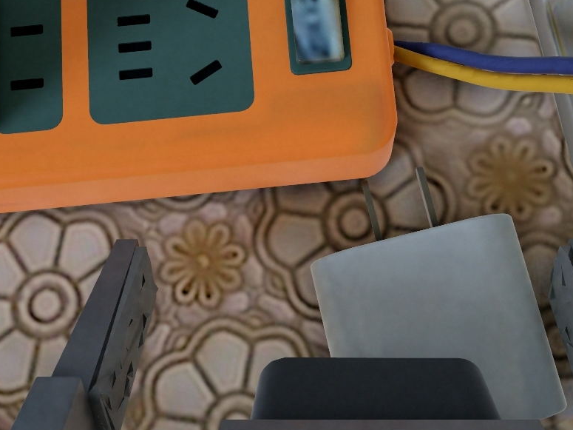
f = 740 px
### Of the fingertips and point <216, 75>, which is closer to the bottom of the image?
The fingertips

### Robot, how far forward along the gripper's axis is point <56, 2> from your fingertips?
1.7 in

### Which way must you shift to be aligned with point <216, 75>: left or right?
Left

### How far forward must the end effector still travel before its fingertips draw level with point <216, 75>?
1.1 in

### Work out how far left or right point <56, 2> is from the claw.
Left by 2.6 in

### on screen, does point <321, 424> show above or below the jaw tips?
Below

